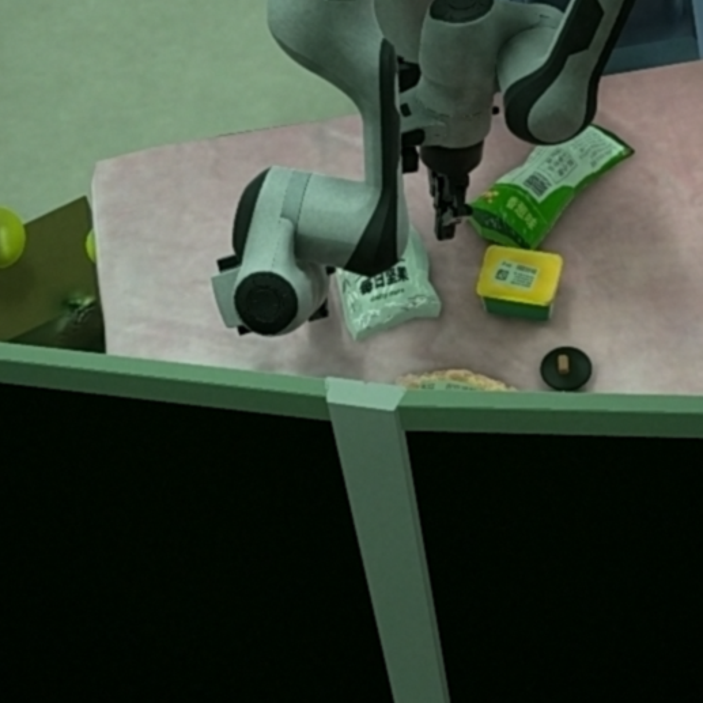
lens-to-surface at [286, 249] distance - 2.2 m.
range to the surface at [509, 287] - 2.5 m.
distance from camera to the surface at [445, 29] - 2.3 m.
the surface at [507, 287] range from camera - 2.5 m.
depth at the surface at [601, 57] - 2.3 m.
